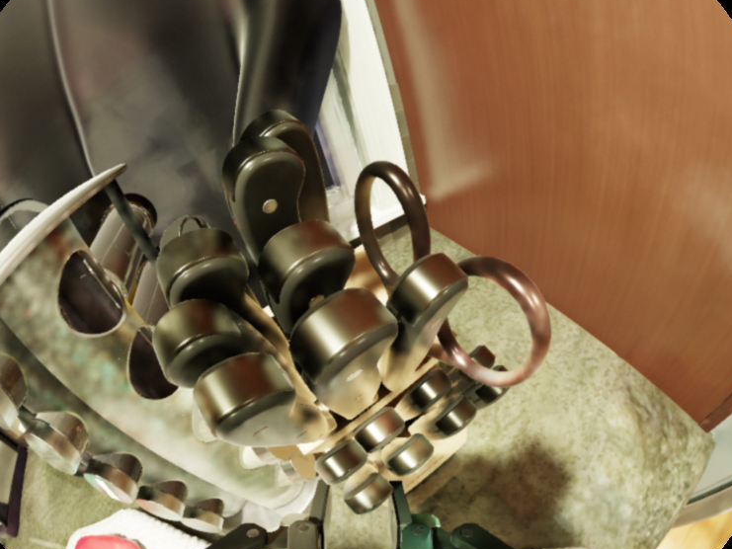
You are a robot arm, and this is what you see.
What depth would a depth sensor at the camera report for the spot at pixel <224, 494>? Round it. Answer in a sentence. Answer: From the lens, the spot at pixel <224, 494> is about 23 centimetres away.
What depth would a depth sensor at the camera report for the knife @ <366, 487>? Round it. Answer in a sentence. Answer: From the lens, the knife @ <366, 487> is about 10 centimetres away.
What depth would a depth sensor at the camera report for the spot at pixel <419, 480>? Round it. Answer in a sentence. Answer: From the lens, the spot at pixel <419, 480> is about 25 centimetres away.
What depth would a depth sensor at the camera report for the spot at pixel <677, 156>? Round it. Answer in a sentence. Answer: From the lens, the spot at pixel <677, 156> is about 15 centimetres away.
